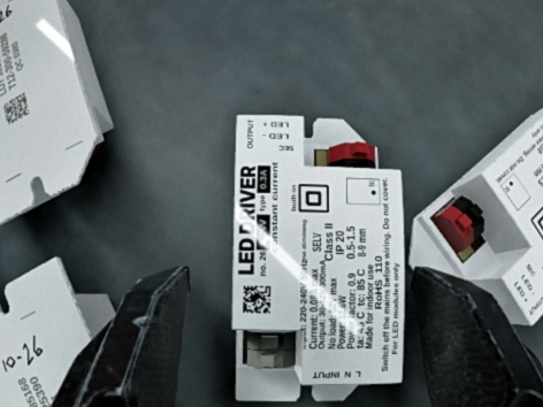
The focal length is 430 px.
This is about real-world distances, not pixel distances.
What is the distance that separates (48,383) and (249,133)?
78 mm

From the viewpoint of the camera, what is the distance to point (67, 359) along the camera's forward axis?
0.089 meters

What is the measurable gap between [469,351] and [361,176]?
0.047m

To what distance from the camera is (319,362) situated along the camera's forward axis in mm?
90

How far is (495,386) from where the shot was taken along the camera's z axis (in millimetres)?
59

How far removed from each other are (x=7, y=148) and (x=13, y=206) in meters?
0.017

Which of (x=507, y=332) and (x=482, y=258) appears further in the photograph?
(x=482, y=258)

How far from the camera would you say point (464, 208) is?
0.110 meters

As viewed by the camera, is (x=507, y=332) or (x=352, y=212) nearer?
(x=507, y=332)

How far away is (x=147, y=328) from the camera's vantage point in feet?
0.219

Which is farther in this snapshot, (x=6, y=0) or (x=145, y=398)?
(x=6, y=0)

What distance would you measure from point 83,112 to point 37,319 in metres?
0.054

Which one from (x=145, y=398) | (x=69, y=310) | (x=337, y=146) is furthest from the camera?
(x=337, y=146)

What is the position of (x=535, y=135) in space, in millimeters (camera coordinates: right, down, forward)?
(74, -21, 104)

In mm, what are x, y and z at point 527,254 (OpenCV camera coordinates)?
(66, 12, 97)

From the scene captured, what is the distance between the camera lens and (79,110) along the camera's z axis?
102 millimetres

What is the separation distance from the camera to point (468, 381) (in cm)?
6.9

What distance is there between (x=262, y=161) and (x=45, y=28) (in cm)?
7.7

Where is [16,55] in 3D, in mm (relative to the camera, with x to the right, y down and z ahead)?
(-73, -45, 106)

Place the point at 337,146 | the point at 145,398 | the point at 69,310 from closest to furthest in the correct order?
the point at 145,398 → the point at 69,310 → the point at 337,146

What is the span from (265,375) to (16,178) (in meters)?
0.086

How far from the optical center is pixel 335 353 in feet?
0.298

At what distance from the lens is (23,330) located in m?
0.090
